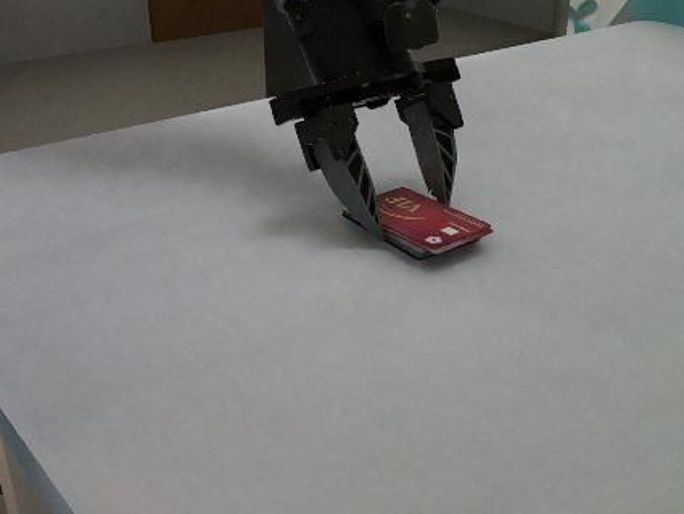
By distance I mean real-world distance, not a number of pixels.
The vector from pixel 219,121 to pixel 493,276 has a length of fourteen inches.
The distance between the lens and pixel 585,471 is fifteen inches.
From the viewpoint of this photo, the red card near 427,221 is twenty-three inches away.
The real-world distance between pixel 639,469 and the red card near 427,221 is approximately nine inches.
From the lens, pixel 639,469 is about fifteen inches away.
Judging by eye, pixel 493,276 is twenty-one inches from the camera.
